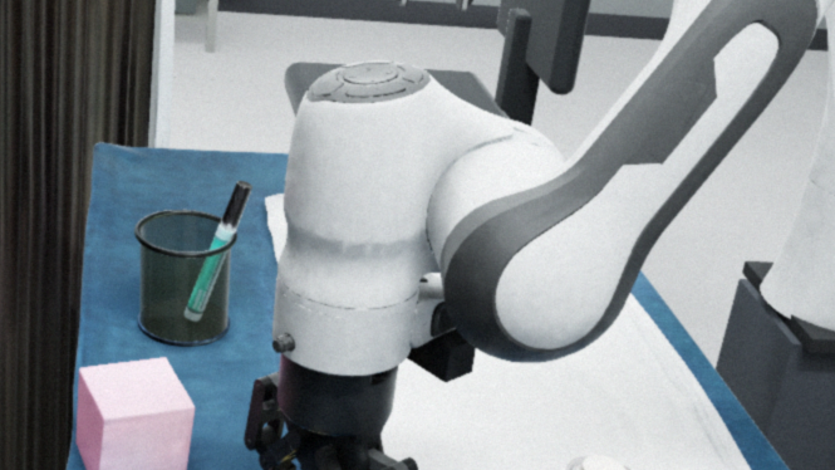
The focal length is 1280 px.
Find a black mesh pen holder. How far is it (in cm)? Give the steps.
Location: (183, 255)
Opposite edges: (185, 210), (185, 346)
Size in the image = 346 - 210 = 136 px
True size ≈ 12.8 cm
Distance = focal length · true size / size in the image = 1280 · 12.8 / 136 = 120.5 cm
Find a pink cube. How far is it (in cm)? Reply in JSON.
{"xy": [126, 451], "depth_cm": 93.6}
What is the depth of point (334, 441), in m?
0.813
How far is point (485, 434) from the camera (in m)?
1.067
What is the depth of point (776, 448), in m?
1.359
